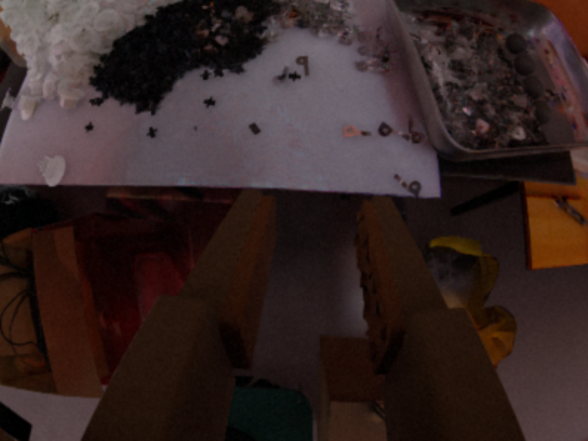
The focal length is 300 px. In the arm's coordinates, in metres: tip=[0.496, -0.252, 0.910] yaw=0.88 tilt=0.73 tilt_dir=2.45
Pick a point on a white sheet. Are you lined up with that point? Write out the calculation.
White sheet: pixel (360, 166)
Spot straight below the gripper: (310, 262)
Gap right in the image ≈ 0.034 m
Gap up in the image ≈ 0.067 m
Image right, in the arm's axes = (cos(yaw), sin(yaw)) = (cos(0.88), sin(0.88)) = (0.637, 0.771)
Image up, in the arm's axes = (-sin(yaw), cos(yaw)) = (-0.771, 0.637)
Move = gap right * image right + gap up * image up = 0.034 * (0.637, 0.771) + 0.067 * (-0.771, 0.637) = (-0.030, 0.069) m
New position = tip + move = (0.496, -0.252) + (-0.030, 0.069) = (0.466, -0.183) m
Length of the move = sqrt((-0.030)^2 + 0.069^2) = 0.075 m
Lined up (within 0.02 m)? 0.075 >= 0.02, so no
